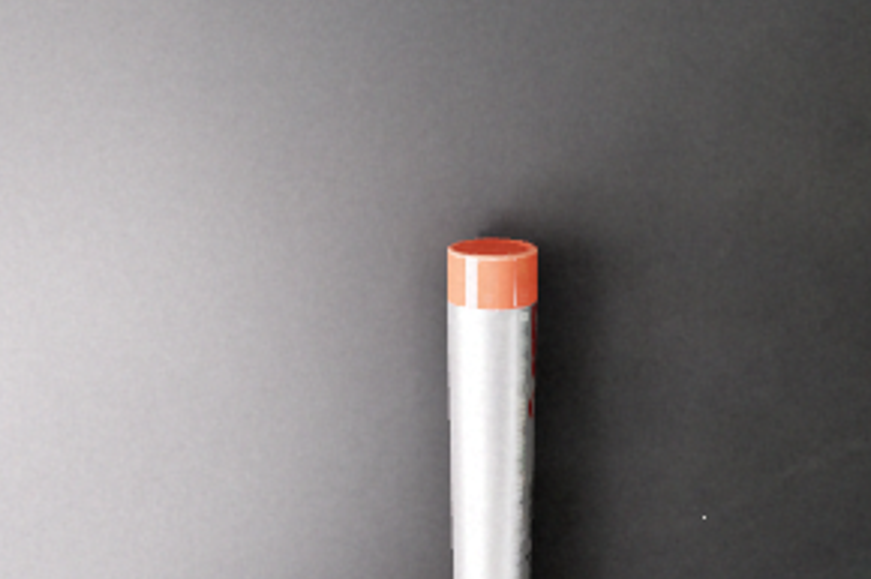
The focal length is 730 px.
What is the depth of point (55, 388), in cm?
15.2
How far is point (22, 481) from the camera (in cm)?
16.0
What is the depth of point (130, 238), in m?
0.140
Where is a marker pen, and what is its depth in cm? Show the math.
Position in the image: (488, 382)
Edge pixels: (450, 454), (533, 454)
Apparent span = 533 − 450 = 83 px
Physical span ≈ 1.6 cm
Depth = focal length × physical span ÷ apparent span = 730 × 1.6 ÷ 83 = 14.1 cm
